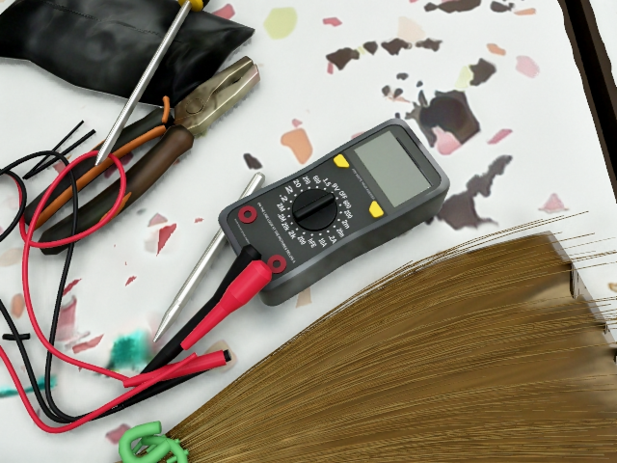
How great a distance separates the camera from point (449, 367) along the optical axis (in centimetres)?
31.1

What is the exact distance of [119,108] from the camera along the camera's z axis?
405mm

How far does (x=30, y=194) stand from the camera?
383mm

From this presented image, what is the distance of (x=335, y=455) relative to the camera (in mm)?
291

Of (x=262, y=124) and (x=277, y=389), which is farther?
(x=262, y=124)

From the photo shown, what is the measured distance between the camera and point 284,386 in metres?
0.31

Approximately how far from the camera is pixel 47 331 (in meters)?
0.35

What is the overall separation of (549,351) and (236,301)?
182 millimetres

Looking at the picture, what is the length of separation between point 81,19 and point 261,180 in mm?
193

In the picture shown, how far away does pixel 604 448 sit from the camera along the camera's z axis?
29.4cm

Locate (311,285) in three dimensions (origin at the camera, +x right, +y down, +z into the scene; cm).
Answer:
(0.2, 3.3, 34.0)

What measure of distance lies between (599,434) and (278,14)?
0.36 meters

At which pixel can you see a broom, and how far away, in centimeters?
(426, 392), 30.5 centimeters

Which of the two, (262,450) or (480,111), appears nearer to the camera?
(262,450)

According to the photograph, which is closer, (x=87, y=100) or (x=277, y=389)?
(x=277, y=389)

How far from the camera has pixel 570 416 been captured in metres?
0.30

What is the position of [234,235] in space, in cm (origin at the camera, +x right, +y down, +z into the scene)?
(-4.3, 0.3, 32.0)

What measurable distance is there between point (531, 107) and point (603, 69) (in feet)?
0.21

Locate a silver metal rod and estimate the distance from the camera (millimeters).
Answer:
(217, 245), 352 millimeters
